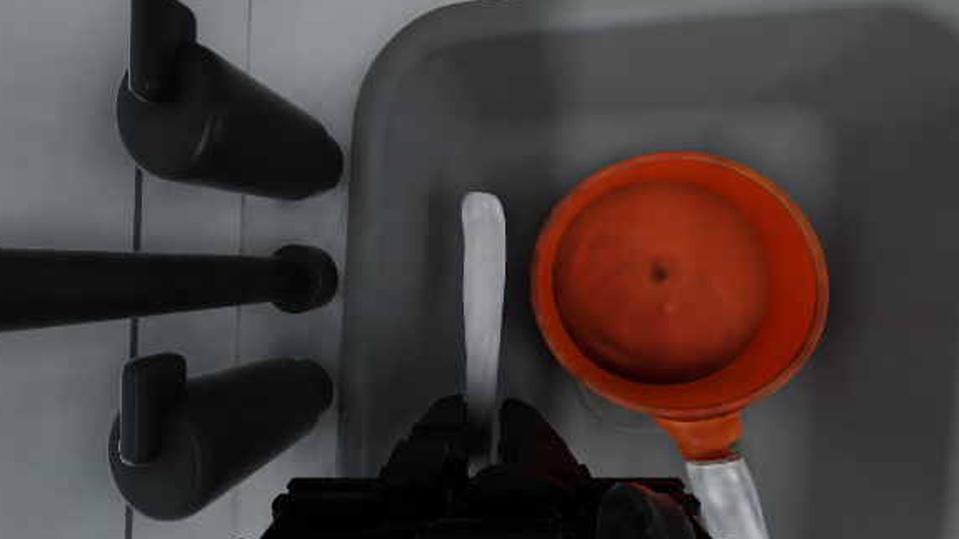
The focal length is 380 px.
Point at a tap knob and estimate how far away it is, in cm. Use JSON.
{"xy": [202, 144], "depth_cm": 8.2}
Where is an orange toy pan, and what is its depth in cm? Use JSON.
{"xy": [622, 291], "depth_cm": 15.1}
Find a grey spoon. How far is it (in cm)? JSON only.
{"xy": [482, 322], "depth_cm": 12.5}
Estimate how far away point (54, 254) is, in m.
0.069
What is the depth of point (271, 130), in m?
0.095
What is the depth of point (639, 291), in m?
0.150
